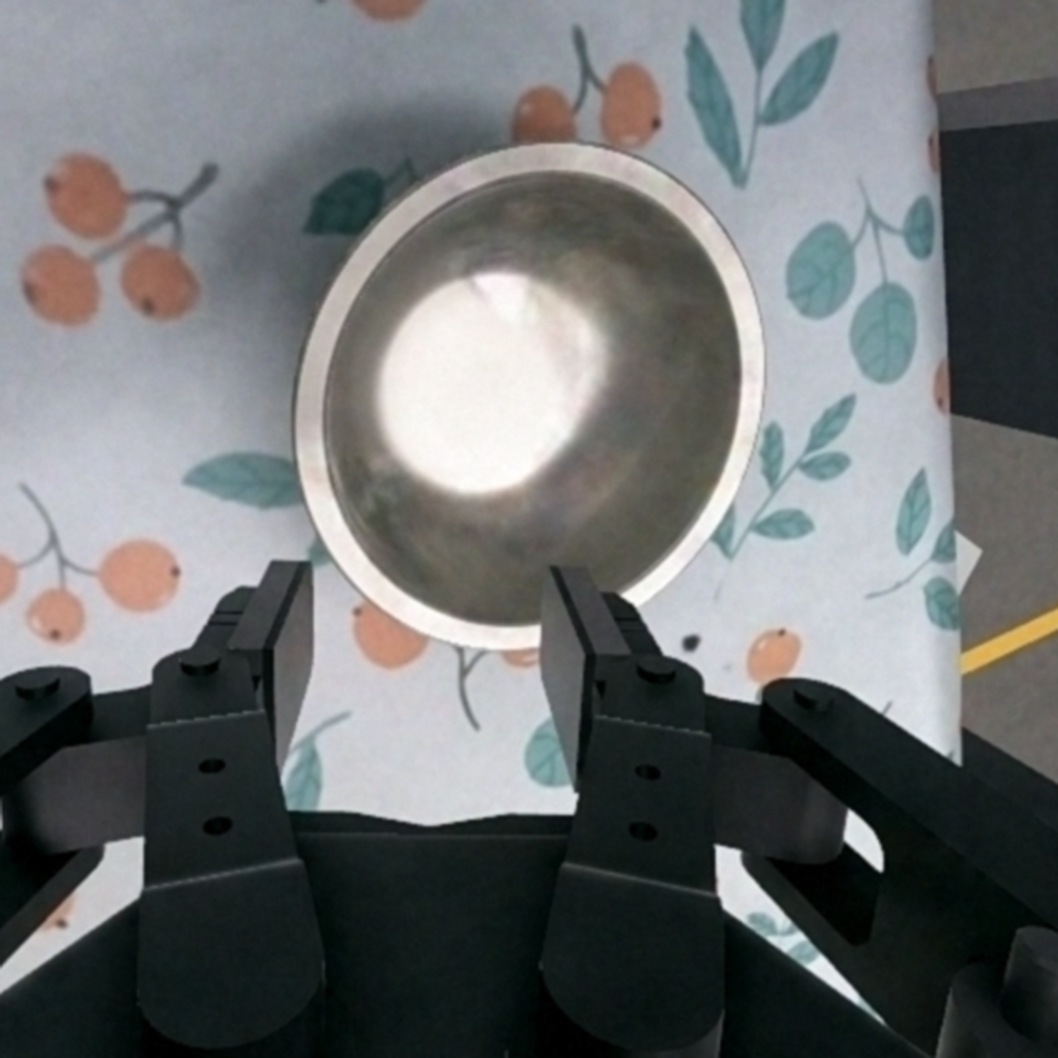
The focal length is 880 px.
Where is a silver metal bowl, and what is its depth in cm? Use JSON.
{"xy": [610, 416], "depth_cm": 28.2}
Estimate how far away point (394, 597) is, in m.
0.23
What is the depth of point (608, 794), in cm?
8.1
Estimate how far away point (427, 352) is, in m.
0.26
